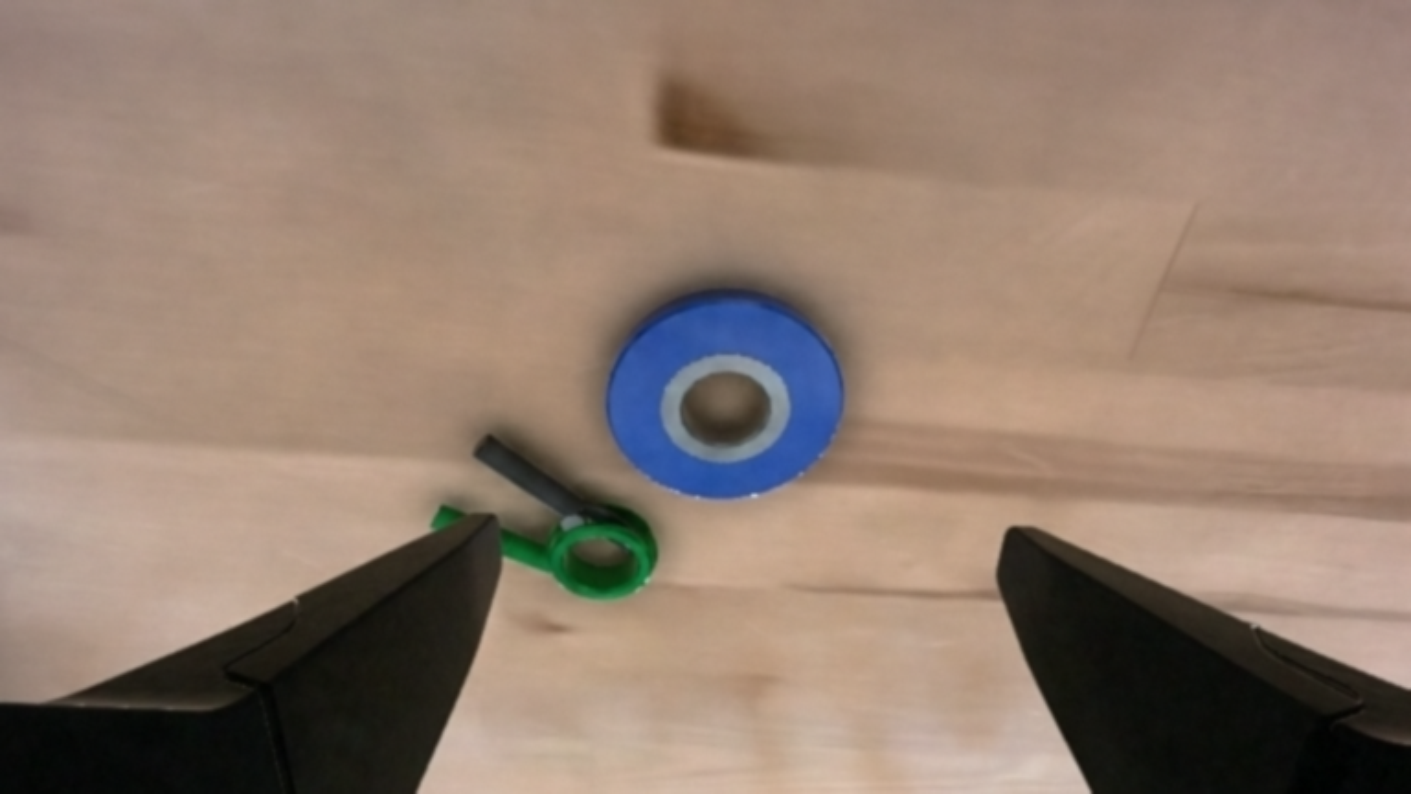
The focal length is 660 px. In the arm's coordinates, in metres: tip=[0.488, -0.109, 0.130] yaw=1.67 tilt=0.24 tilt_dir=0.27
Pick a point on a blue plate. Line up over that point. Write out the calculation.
Blue plate: at (779, 335)
Where the gripper would land: (727, 349)
Gap right in the image ≈ 0.013 m
Gap up in the image ≈ 0.004 m
Image right, in the arm's axes = (cos(yaw), sin(yaw)) = (cos(1.67), sin(1.67)) = (-0.099, 0.995)
Image up, in the arm's axes = (-sin(yaw), cos(yaw)) = (-0.995, -0.099)
Move = gap right * image right + gap up * image up = 0.013 * (-0.099, 0.995) + 0.004 * (-0.995, -0.099) = (-0.005, 0.013) m
New position = tip + move = (0.488, -0.109) + (-0.005, 0.013) = (0.483, -0.096) m
Length of the move = sqrt((-0.005)^2 + 0.013^2) = 0.014 m
Lined up before moving (within 0.02 m)? 0.014 < 0.02, so yes
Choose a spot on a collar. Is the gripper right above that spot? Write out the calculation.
Collar: at (616, 532)
Where the gripper would land: (727, 349)
Gap right in the image ≈ -0.031 m
Gap up in the image ≈ -0.059 m
Image right, in the arm's axes = (cos(yaw), sin(yaw)) = (cos(1.67), sin(1.67)) = (-0.099, 0.995)
Image up, in the arm's axes = (-sin(yaw), cos(yaw)) = (-0.995, -0.099)
Move = gap right * image right + gap up * image up = -0.031 * (-0.099, 0.995) + (-0.059) * (-0.995, -0.099) = (0.062, -0.025) m
New position = tip + move = (0.488, -0.109) + (0.062, -0.025) = (0.550, -0.134) m
Length of the move = sqrt(0.062^2 + (-0.025)^2) = 0.067 m
Lined up (within 0.02 m)? 0.067 >= 0.02, so no
